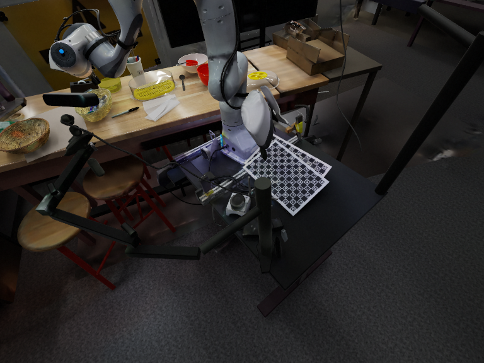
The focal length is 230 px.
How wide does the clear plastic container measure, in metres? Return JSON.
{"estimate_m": 0.23}
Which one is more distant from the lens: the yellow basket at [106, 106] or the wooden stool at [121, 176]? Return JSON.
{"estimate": "wooden stool"}
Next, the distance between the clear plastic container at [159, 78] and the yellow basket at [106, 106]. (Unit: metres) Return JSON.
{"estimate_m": 0.32}
